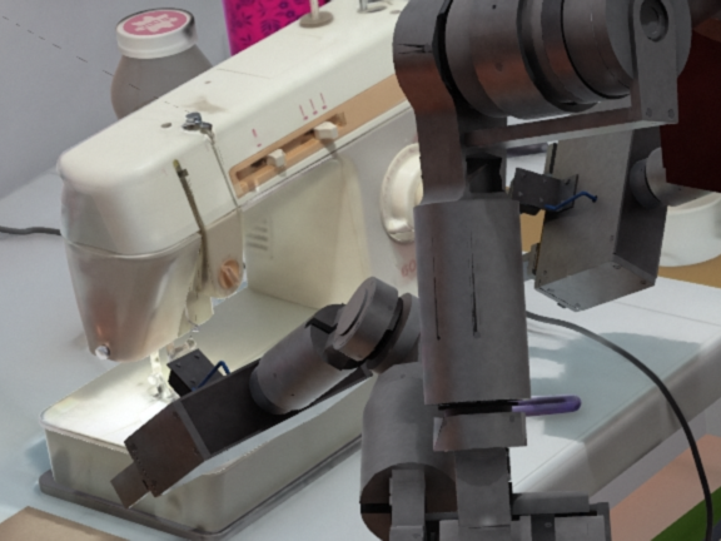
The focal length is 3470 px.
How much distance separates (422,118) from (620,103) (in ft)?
1.968

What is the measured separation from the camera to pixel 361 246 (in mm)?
2607

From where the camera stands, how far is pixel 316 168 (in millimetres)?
2593

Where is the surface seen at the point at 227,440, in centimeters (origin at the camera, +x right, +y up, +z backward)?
(-8.5, -10.9, -222.0)

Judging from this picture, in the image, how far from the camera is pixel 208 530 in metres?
2.500

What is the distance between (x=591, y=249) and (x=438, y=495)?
0.511m

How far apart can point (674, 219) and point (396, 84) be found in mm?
315

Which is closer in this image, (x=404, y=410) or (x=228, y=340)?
(x=404, y=410)

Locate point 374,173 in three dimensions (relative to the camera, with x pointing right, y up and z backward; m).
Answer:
(0.011, 0.073, -2.601)

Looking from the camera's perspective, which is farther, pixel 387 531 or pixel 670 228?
pixel 670 228

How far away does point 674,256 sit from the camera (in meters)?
2.818

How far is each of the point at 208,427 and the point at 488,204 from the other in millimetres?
371

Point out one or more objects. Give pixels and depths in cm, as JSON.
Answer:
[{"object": "black power cord", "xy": [635, 360], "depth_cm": 266.6}]

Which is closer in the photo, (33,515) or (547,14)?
(547,14)

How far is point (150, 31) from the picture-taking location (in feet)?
9.951

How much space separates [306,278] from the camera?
266.7 cm

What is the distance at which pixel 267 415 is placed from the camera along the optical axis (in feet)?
7.349

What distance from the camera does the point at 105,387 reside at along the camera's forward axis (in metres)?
2.593
